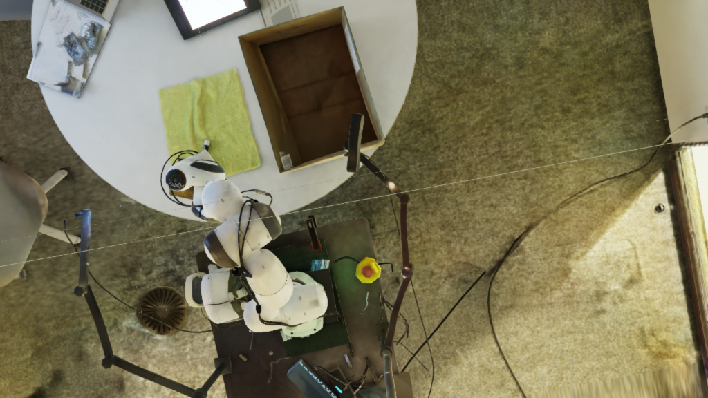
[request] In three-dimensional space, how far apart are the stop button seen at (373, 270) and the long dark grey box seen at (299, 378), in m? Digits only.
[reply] 0.46
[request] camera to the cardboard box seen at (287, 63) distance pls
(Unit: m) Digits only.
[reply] 2.72
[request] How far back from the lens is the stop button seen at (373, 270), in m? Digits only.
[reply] 2.62
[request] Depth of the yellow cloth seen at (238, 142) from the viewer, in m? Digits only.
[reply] 2.74
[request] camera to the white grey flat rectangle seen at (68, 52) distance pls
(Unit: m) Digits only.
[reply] 2.72
